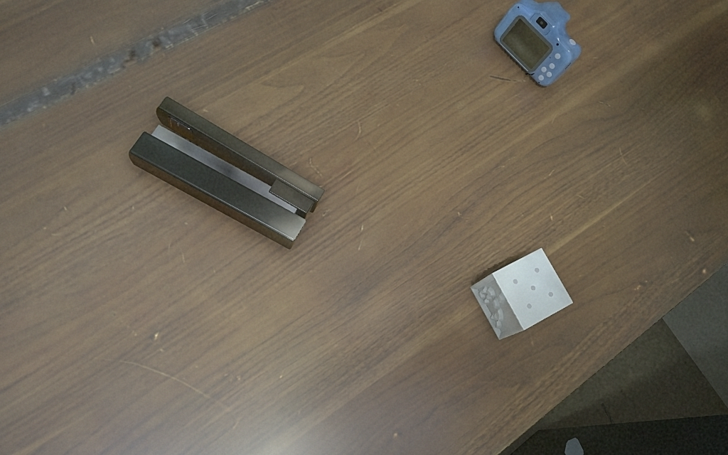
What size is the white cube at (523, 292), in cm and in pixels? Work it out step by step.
True size ≈ 7.4 cm
Edge pixels: (484, 314), (557, 274)
Size in pixels = √((557 − 484)² + (314 − 274)²) = 83 px
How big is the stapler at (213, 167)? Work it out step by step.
True size ≈ 14.6 cm
Edge pixels: (153, 132), (305, 222)
Size in pixels = √((305 − 153)² + (222 − 132)²) = 177 px
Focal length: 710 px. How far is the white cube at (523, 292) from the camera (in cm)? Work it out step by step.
Depth = focal length × true size / size in pixels = 710 × 7.4 / 83 = 63.3 cm
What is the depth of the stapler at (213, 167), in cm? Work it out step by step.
Depth = focal length × true size / size in pixels = 710 × 14.6 / 177 = 58.6 cm
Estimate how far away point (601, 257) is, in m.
0.681
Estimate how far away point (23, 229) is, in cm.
57.2
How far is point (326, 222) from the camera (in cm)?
63.0
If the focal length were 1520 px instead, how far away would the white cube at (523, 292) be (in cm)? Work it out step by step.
Depth = focal length × true size / size in pixels = 1520 × 7.4 / 83 = 135.5 cm
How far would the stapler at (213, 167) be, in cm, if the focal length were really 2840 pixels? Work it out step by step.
Depth = focal length × true size / size in pixels = 2840 × 14.6 / 177 = 234.3 cm
